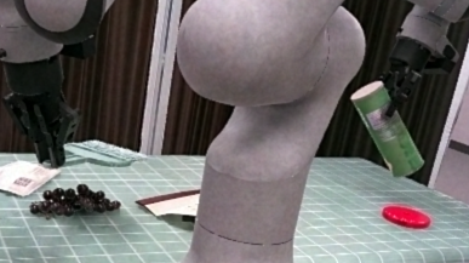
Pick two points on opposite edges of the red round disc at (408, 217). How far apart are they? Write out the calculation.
Real size: about 9.4 cm
Opposite edges: (381, 211), (429, 223)
Size in the image = sqrt((429 - 381)^2 + (223 - 211)^2) = 49 px
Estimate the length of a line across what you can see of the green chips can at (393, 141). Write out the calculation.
Real size: about 19.2 cm
Opposite edges: (370, 97), (410, 174)
Size in the image = sqrt((410 - 370)^2 + (174 - 97)^2) = 87 px
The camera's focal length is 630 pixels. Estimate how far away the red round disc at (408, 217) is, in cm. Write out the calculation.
Distance from the camera = focal length * real size / size in the image = 630 * 9.4 / 49 = 120.9 cm
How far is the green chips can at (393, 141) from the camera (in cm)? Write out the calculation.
Distance from the camera = focal length * real size / size in the image = 630 * 19.2 / 87 = 139.0 cm
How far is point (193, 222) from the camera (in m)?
1.060
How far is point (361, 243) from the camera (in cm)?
112.9
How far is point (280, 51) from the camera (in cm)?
54.0
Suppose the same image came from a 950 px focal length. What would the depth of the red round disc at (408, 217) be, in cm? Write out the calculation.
Distance from the camera = focal length * real size / size in the image = 950 * 9.4 / 49 = 182.2 cm
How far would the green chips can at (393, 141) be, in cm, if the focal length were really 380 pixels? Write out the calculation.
Distance from the camera = focal length * real size / size in the image = 380 * 19.2 / 87 = 83.9 cm
